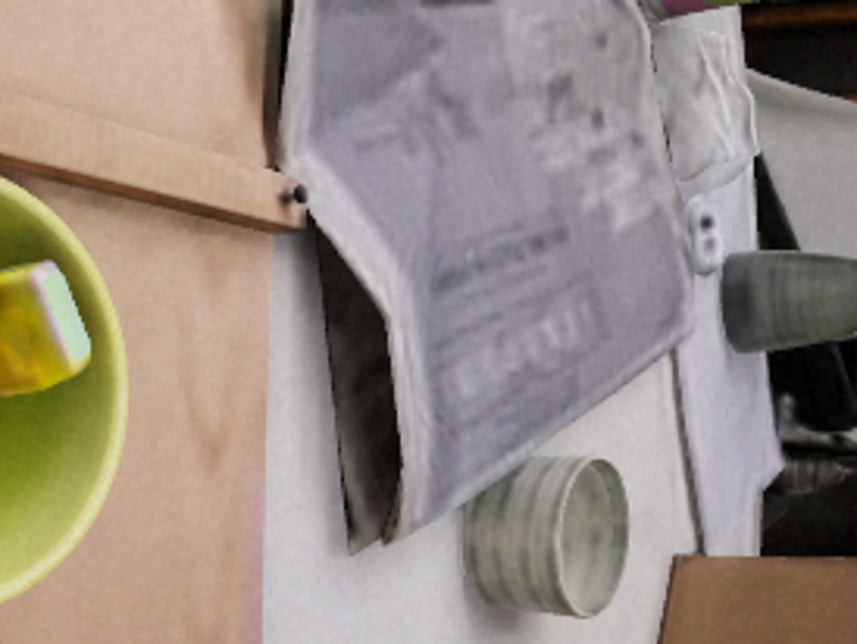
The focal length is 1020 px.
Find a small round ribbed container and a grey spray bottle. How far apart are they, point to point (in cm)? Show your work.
Small round ribbed container: pixel (573, 558), depth ≈ 49.7 cm
Grey spray bottle: pixel (767, 317), depth ≈ 76.0 cm
Difference across the image ≈ 25.6 cm
Depth difference = 76.0 - 49.7 = 26.3 cm
Total distance = sqrt(difference across the image^2 + depth difference^2) = sqrt(25.6^2 + 26.3^2) = 36.7 cm
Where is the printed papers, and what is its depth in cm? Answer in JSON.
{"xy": [486, 151], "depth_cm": 52.2}
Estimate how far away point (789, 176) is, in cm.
163.6
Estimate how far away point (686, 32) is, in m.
0.714
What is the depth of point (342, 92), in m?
0.431
